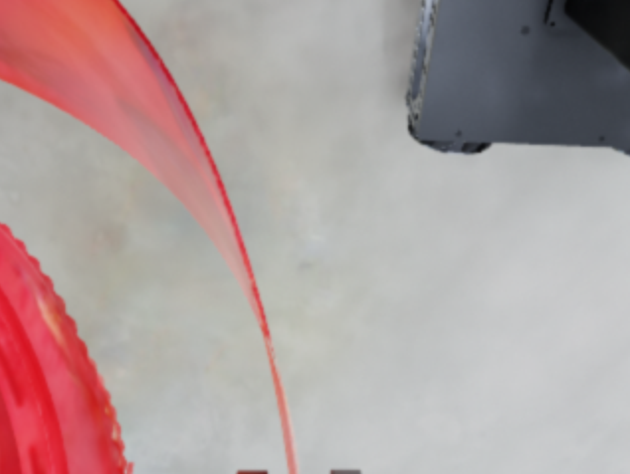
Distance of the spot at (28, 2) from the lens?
0.152m
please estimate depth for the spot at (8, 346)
0.257m
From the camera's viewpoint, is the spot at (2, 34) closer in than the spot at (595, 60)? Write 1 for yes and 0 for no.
1
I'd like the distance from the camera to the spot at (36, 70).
0.200m
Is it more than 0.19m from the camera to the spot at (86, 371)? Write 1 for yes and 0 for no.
1
